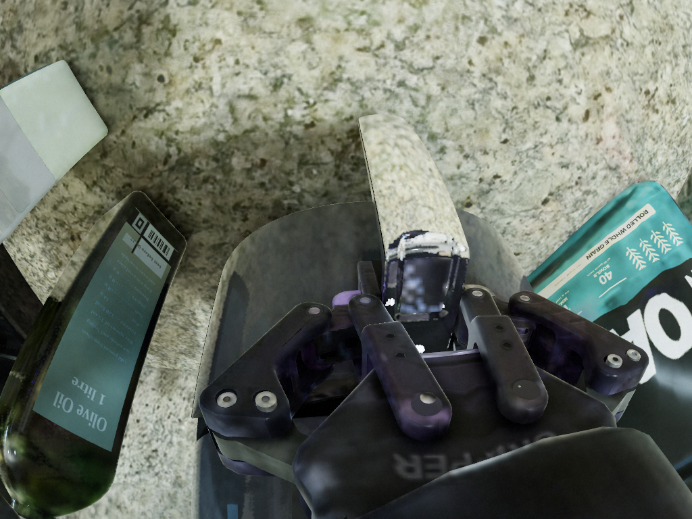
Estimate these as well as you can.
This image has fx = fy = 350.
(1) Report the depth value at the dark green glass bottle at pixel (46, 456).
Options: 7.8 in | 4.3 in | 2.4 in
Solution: 4.3 in
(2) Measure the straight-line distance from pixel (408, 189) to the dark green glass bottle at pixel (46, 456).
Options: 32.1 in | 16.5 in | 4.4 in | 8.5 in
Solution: 8.5 in
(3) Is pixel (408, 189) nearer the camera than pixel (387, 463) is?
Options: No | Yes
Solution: No
